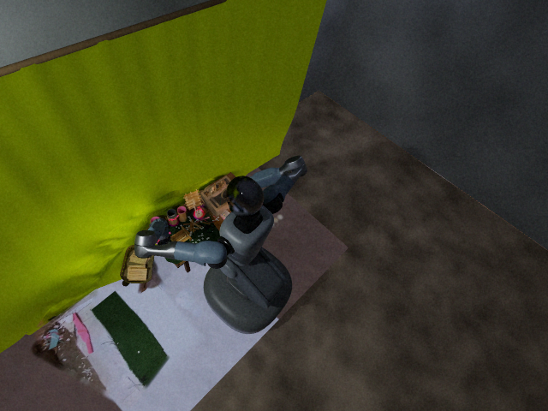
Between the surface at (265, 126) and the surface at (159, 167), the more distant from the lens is the surface at (265, 126).
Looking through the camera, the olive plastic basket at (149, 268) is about 2.00m away.
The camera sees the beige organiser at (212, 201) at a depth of 2.17m.
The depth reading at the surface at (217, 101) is 1.73m.
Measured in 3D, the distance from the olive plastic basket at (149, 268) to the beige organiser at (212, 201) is 0.63m.
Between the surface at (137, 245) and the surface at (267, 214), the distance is 0.63m.
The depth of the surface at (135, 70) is 1.21m.
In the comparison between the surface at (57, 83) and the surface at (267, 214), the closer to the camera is the surface at (57, 83).
